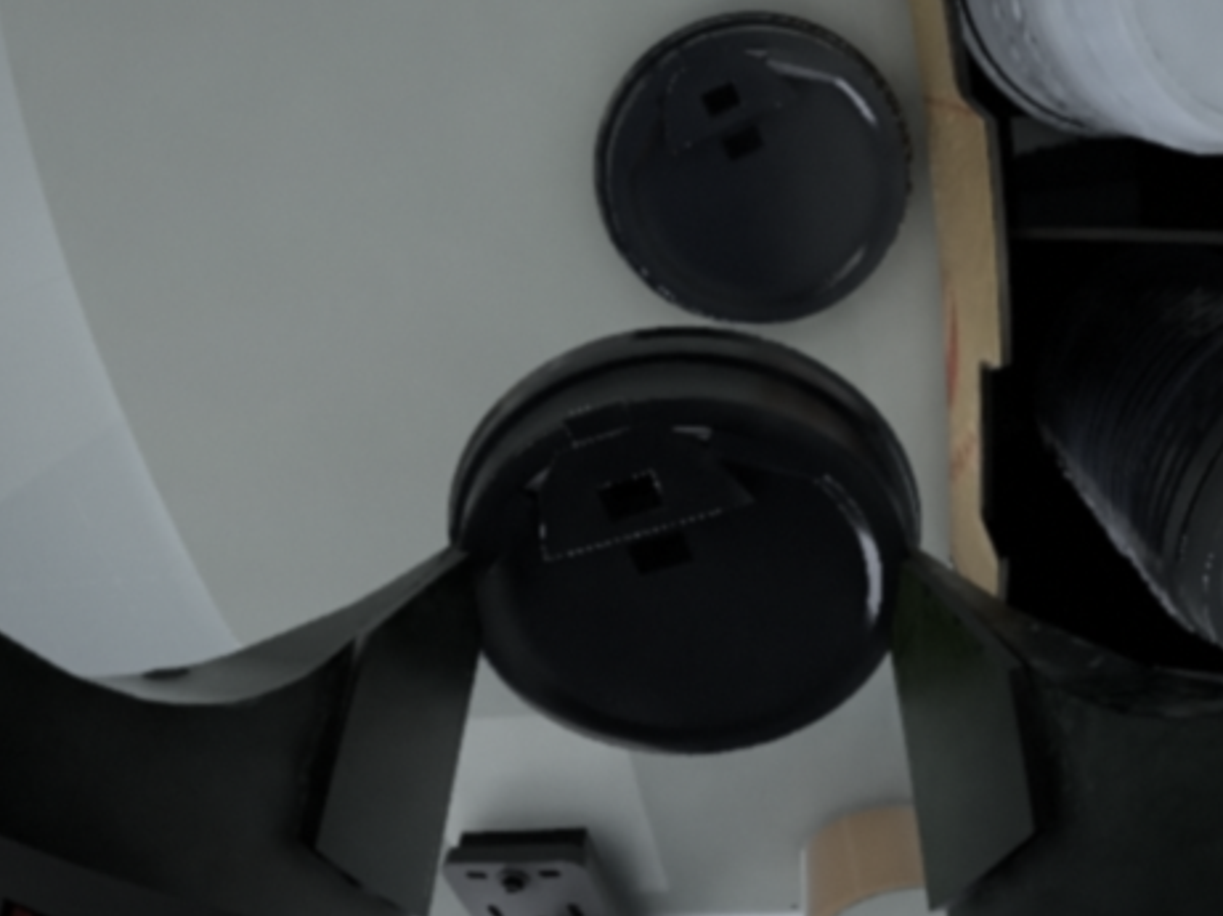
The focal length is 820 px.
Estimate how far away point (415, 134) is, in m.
0.226
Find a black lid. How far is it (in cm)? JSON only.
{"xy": [720, 189], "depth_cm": 21.4}
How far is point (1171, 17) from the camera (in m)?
0.138
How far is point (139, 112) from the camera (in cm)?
22.4
